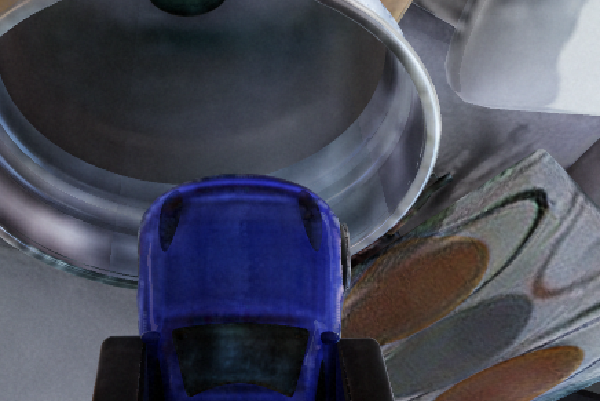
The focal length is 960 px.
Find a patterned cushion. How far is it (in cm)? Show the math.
Pixel: (525, 252)
Edges: (457, 201), (561, 398)
Apparent size = √((561 - 457)² + (398 - 201)²) = 223 px
Actual size ≈ 27.7 cm
Depth = focal length × actual size / apparent size = 960 × 27.7 / 223 = 119.2 cm
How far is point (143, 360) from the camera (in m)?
0.14
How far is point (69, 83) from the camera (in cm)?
23.5
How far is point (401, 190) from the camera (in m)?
0.20
